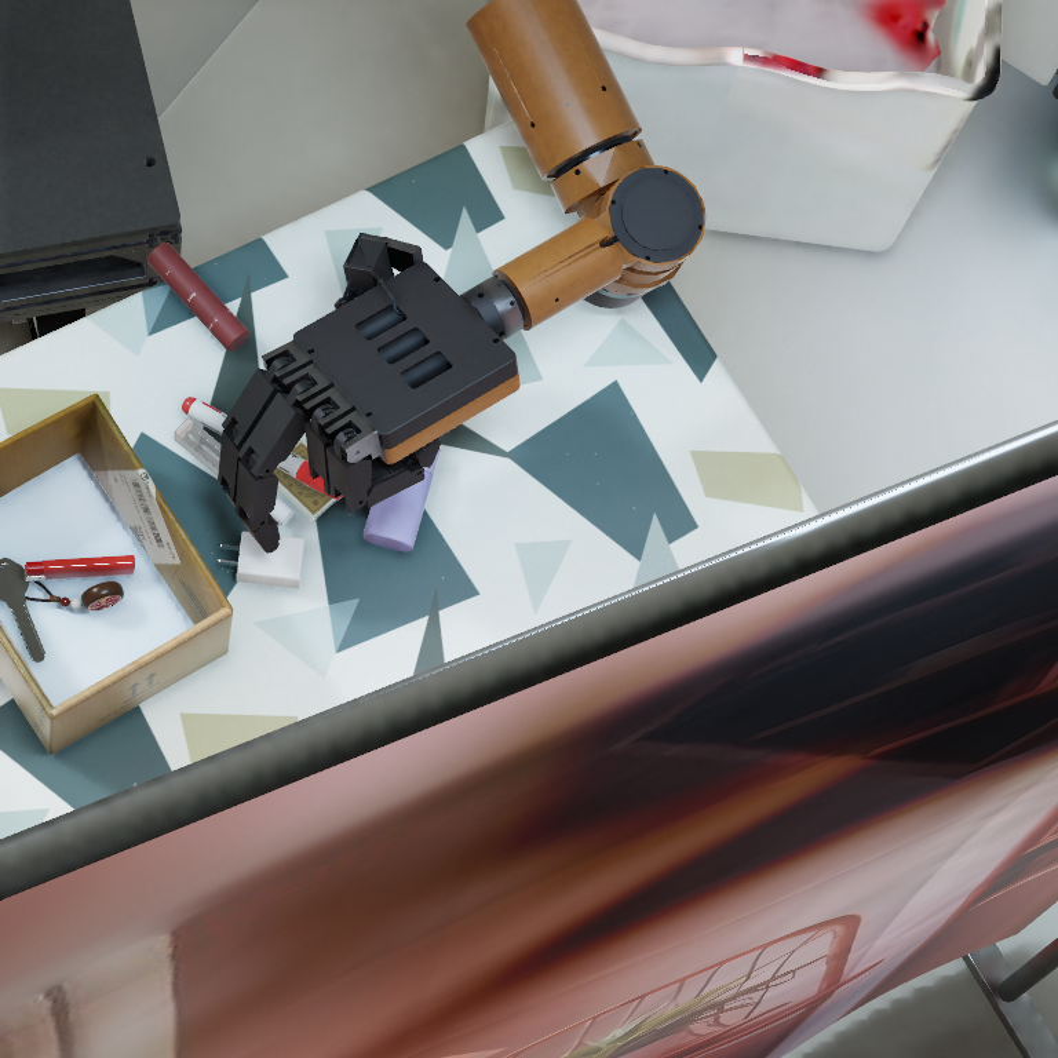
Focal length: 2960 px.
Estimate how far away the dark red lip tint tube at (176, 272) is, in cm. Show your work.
True size: about 7.3 cm
Edge pixels: (154, 248), (214, 315)
Apparent size = sqrt((214 - 154)^2 + (315 - 248)^2) = 90 px
Depth = focal length * true size / apparent size = 2960 * 7.3 / 90 = 240.1 cm
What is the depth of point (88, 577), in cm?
222.7
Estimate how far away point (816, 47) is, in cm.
269.9
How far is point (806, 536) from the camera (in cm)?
97.0
